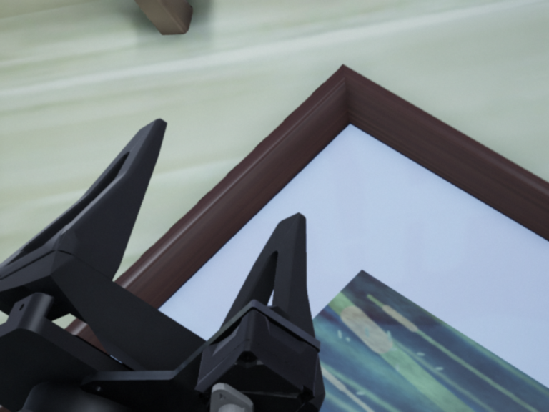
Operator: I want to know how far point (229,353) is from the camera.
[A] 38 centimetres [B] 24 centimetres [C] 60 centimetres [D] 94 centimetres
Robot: C
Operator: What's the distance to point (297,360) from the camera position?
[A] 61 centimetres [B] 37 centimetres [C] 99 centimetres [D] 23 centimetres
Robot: A
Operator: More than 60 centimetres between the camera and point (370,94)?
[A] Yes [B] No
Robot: A
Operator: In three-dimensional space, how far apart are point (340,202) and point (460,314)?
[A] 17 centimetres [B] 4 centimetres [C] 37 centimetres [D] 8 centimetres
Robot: D
